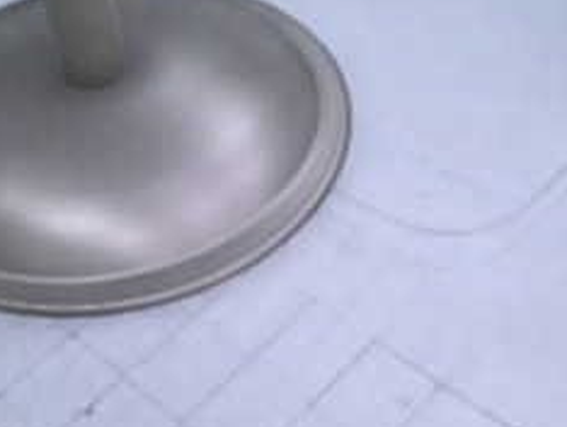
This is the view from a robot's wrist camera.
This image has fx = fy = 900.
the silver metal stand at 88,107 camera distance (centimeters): 25.0
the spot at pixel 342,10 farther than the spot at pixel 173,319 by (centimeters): 8.8
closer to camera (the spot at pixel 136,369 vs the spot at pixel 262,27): spot at pixel 136,369
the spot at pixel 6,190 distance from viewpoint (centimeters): 23.7
